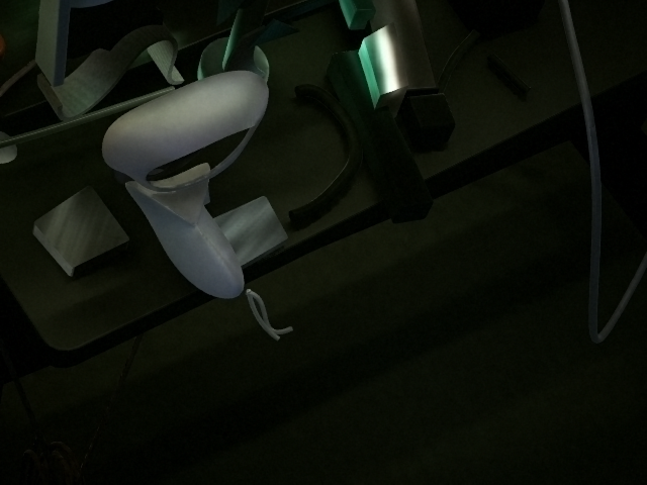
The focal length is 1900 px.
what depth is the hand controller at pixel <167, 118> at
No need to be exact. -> about 3 ft
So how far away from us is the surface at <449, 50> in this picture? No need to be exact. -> about 4 ft
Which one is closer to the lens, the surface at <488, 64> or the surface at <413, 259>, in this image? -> the surface at <488, 64>
